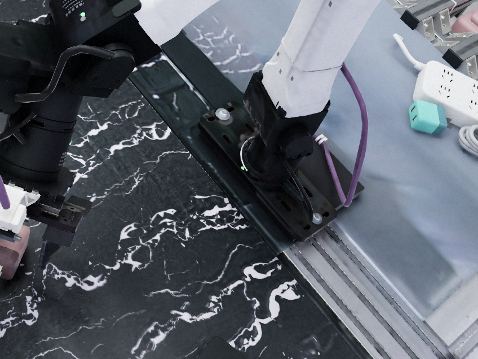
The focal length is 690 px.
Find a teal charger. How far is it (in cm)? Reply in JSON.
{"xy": [420, 112], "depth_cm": 98.9}
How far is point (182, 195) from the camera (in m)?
0.822
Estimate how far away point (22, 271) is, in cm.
71.1
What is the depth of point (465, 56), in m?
1.110
